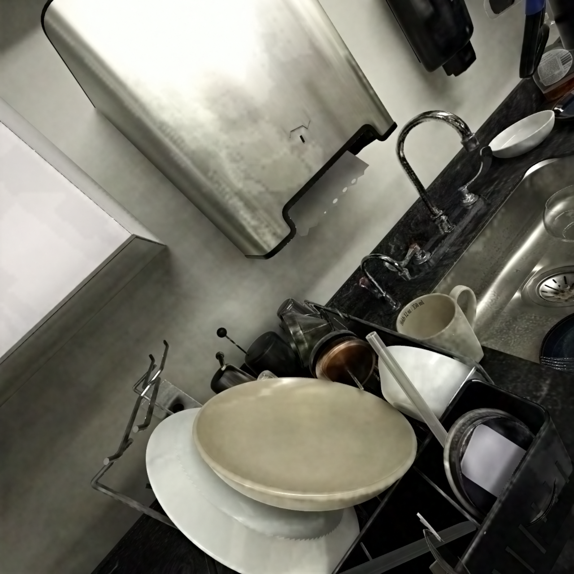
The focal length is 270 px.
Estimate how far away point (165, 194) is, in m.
0.525
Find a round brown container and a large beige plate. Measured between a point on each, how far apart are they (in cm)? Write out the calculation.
Round brown container: at (338, 351), depth ~ 37.2 cm
Large beige plate: at (285, 422), depth ~ 31.9 cm
Difference in the image plane ~ 10.3 cm
Depth difference = 37.2 - 31.9 = 5.3 cm
Distance = sqrt(difference in the image plane**2 + depth difference**2) = sqrt(10.3**2 + 5.3**2) = 11.6 cm
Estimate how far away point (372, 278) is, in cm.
60.1
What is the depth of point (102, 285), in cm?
31.3
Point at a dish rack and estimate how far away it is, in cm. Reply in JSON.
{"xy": [156, 515], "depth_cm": 22.3}
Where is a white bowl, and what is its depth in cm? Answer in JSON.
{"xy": [528, 131], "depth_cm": 72.9}
